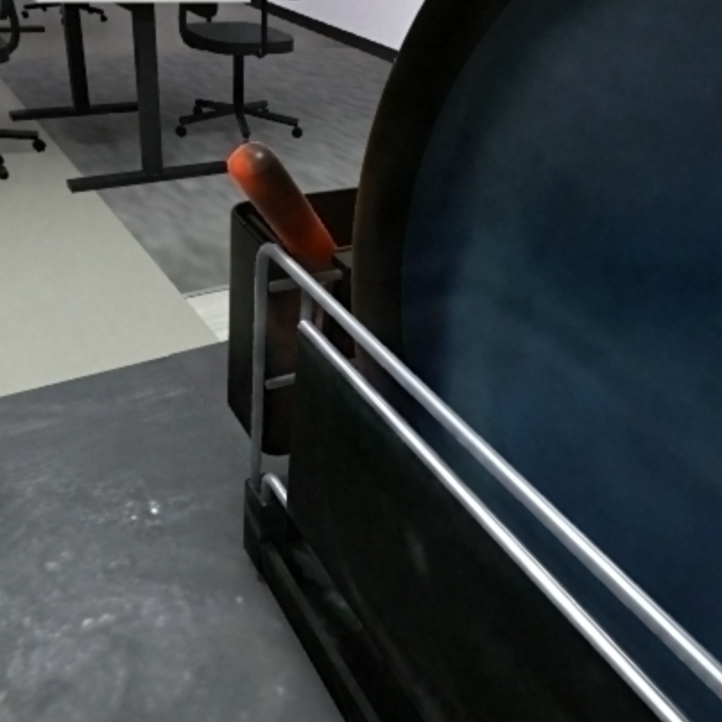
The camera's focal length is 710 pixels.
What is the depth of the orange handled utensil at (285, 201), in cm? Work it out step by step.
Actual size ≈ 1.6 cm
Edge pixels: (264, 218), (300, 191)
Size in pixels = √((300 − 264)² + (218 − 191)²) = 45 px
Distance = focal length × actual size ÷ size in pixels = 710 × 1.6 ÷ 45 = 25.2 cm
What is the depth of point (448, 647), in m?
0.190
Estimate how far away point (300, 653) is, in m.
0.301
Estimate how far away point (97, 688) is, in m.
0.280
